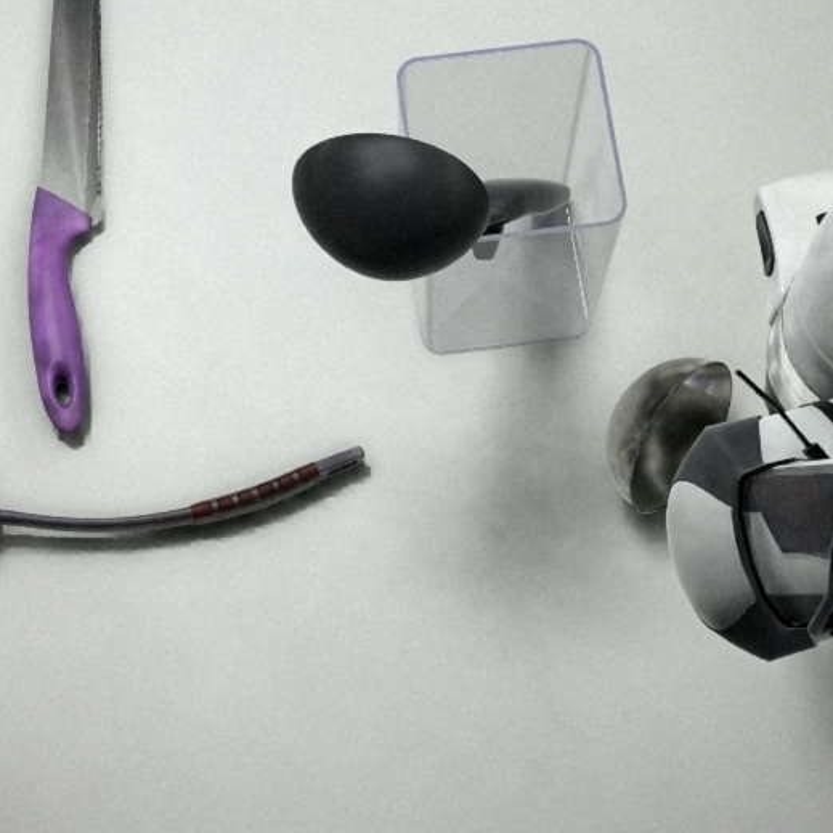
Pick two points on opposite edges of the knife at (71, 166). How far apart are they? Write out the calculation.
Physical size: about 3.1 cm
Edges: (41, 164), (97, 169)
Size in pixels = sqrt((97 - 41)^2 + (169 - 164)^2) = 56 px
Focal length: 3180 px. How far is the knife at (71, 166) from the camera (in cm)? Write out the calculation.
Distance from the camera = focal length * physical size / size in pixels = 3180 * 3.1 / 56 = 176.0 cm
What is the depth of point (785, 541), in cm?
121.4
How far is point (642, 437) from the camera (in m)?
1.630
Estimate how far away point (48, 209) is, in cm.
174.2
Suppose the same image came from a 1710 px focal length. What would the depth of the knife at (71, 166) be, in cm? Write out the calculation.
Distance from the camera = focal length * physical size / size in pixels = 1710 * 3.1 / 56 = 94.7 cm
